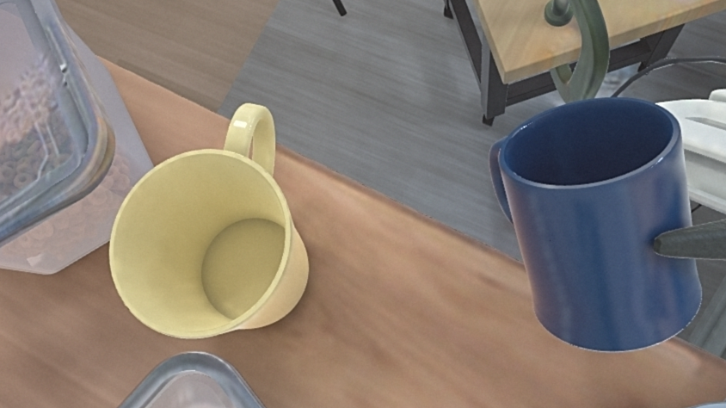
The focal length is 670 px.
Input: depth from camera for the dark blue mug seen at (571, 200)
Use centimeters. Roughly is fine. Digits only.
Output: 29
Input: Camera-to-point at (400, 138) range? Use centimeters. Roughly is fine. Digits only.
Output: 147
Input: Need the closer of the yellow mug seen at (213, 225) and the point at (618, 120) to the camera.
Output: point at (618, 120)
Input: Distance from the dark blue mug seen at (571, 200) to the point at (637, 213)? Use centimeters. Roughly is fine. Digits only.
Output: 3
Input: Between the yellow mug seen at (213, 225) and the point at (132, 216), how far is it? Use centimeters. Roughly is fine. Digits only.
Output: 8
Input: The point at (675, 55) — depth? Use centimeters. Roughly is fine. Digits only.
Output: 142
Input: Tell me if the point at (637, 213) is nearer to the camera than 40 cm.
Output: Yep
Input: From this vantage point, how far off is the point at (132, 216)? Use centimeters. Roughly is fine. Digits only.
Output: 40
